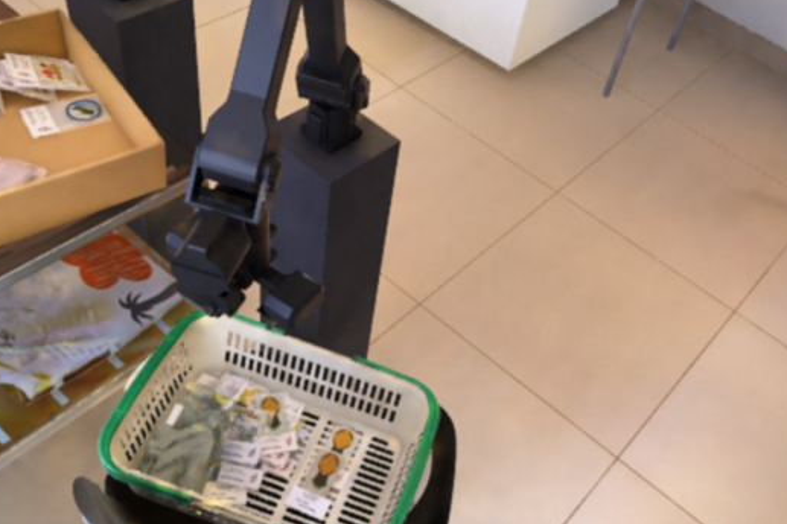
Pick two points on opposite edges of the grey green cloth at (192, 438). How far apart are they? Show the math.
True span: about 9.9 cm
Opposite edges: (162, 423), (222, 453)
Span in pixels = sqrt((222 - 162)^2 + (453 - 423)^2) = 67 px
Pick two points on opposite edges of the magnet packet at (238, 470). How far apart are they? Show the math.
True span: about 6.2 cm
Opposite edges: (220, 467), (263, 475)
Span in pixels = sqrt((263 - 220)^2 + (475 - 467)^2) = 44 px
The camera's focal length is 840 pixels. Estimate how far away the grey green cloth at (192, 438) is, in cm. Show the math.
Distance from the camera = focal length * true span / span in pixels = 840 * 9.9 / 67 = 124.1 cm
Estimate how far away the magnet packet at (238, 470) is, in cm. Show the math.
Distance from the camera = focal length * true span / span in pixels = 840 * 6.2 / 44 = 118.4 cm
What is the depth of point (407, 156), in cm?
241.2
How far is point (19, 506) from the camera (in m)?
1.567
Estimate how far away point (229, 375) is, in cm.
131.9
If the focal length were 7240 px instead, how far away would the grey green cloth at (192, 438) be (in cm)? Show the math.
Distance from the camera = focal length * true span / span in pixels = 7240 * 9.9 / 67 = 1069.8 cm
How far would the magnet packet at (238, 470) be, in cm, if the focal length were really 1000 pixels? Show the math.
Distance from the camera = focal length * true span / span in pixels = 1000 * 6.2 / 44 = 140.9 cm
